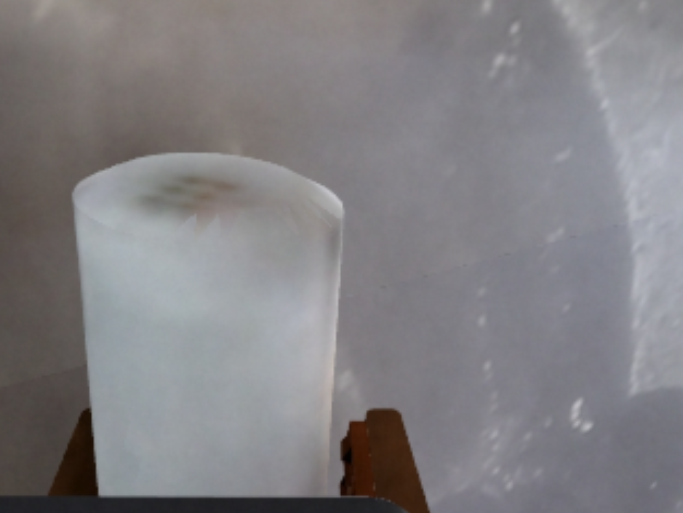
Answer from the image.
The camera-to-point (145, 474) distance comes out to 9 cm.
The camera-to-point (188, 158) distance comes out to 10 cm.
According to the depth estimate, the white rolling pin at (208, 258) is 8 cm from the camera.
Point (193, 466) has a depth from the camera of 9 cm.
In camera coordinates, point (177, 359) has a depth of 8 cm.
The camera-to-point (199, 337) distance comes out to 8 cm.
